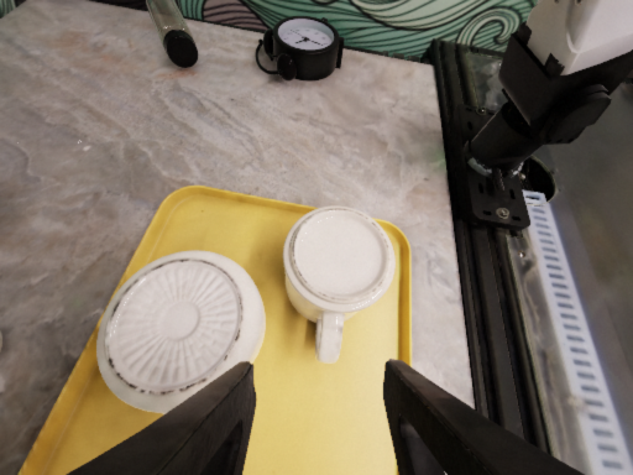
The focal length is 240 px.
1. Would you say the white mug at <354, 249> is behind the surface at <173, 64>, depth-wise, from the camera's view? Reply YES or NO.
NO
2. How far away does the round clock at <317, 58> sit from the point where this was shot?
35.7 cm or so.
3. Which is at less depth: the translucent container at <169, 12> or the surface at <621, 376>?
The surface at <621, 376> is nearer the lens.
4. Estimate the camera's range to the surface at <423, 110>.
I'd say 38.3 cm.
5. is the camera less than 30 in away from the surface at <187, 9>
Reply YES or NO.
YES
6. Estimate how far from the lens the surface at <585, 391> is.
It's roughly 22.8 cm from the lens.
